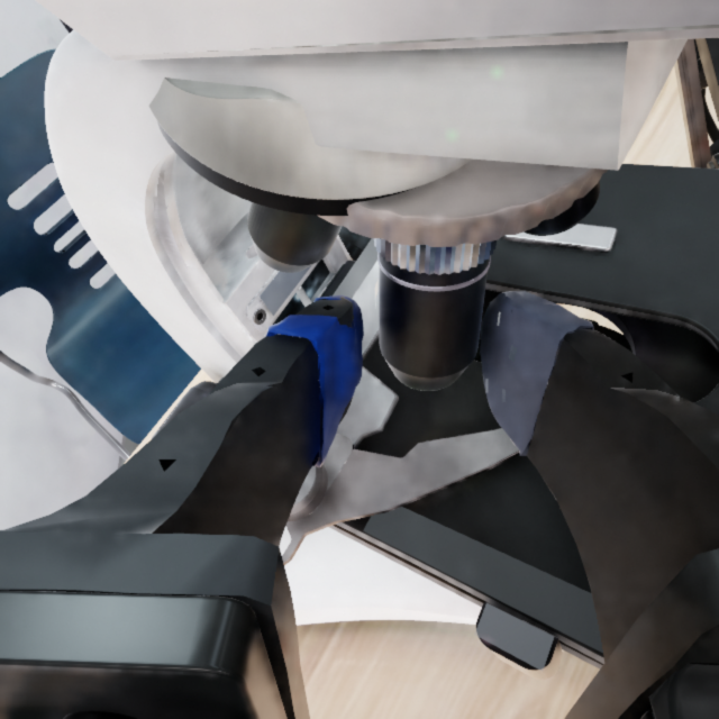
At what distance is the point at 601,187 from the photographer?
0.175 meters

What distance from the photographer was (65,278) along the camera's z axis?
3.519ft

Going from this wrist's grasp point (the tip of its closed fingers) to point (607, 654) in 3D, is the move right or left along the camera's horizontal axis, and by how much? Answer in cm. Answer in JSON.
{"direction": "right", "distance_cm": 2.5}

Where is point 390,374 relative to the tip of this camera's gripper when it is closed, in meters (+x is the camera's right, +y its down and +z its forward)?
(-0.005, 0.018, 0.035)

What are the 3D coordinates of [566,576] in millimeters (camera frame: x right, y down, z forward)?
(43, 45, 115)

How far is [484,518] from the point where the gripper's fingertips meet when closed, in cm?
5.3

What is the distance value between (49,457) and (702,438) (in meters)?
1.260

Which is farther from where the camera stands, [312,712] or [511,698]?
[312,712]

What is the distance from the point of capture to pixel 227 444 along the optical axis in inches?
2.60

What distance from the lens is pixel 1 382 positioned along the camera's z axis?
3.477 ft

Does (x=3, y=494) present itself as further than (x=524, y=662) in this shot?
Yes

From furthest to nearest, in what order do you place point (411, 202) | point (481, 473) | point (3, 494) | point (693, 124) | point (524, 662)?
point (3, 494) > point (693, 124) > point (481, 473) > point (524, 662) > point (411, 202)

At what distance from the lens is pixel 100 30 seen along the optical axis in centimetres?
7.3

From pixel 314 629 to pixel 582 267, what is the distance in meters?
0.245

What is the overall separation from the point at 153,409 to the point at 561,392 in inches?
33.74

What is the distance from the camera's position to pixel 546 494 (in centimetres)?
12.6

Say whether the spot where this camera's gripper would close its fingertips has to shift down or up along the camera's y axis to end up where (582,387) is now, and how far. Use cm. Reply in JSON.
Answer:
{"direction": "down", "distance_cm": 1.8}

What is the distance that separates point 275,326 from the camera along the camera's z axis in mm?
91

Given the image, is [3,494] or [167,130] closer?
[167,130]

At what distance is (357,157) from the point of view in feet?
0.263

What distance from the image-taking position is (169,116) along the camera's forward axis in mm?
88

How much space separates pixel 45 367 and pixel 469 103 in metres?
1.316

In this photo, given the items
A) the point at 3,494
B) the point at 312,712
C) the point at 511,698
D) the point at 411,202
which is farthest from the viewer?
the point at 3,494

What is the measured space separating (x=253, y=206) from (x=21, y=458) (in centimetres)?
112.9

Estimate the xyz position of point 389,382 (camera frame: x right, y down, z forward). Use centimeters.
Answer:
(0.9, 0.7, 15.9)

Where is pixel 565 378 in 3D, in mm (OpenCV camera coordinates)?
(34, 3, 91)

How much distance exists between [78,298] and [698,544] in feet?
3.933
